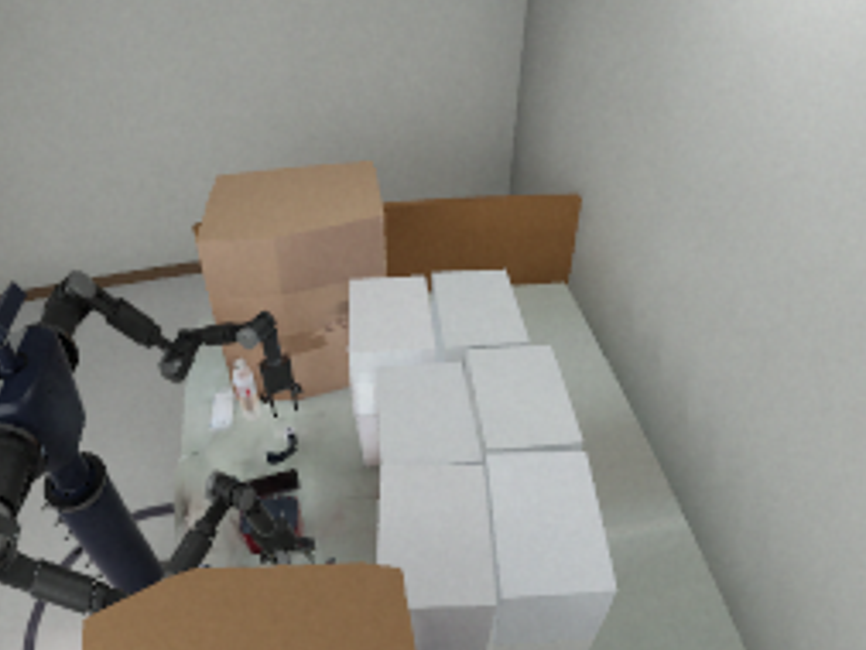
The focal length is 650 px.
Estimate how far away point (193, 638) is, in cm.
86.1
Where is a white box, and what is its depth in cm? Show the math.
Location: (388, 313)
Edges: (349, 347), (433, 347)
Span in the image = 433 - 349 = 84 px
True span ≈ 21.4 cm
Depth = focal length * true span / span in the image = 650 * 21.4 / 84 = 165.6 cm
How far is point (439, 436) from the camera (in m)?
1.47
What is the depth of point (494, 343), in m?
1.66
